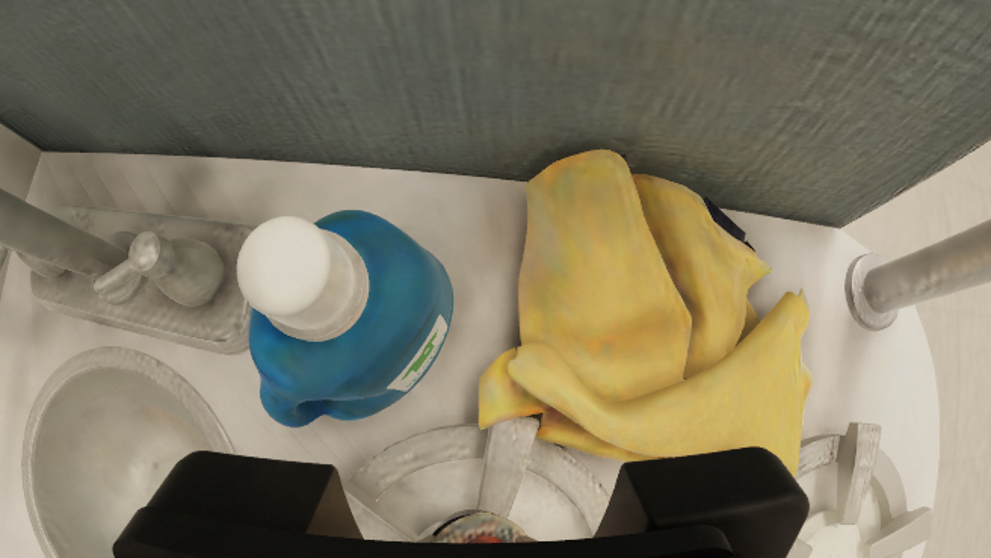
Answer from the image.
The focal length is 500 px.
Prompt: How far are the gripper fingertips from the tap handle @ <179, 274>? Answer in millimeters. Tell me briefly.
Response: Something like 146 millimeters.

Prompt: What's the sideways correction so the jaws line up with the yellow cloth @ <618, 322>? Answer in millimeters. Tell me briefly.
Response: About 54 millimeters right, I think.

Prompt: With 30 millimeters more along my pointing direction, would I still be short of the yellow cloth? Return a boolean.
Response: true

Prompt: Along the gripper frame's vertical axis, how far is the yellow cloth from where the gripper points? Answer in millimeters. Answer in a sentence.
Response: The yellow cloth is 51 millimeters up.

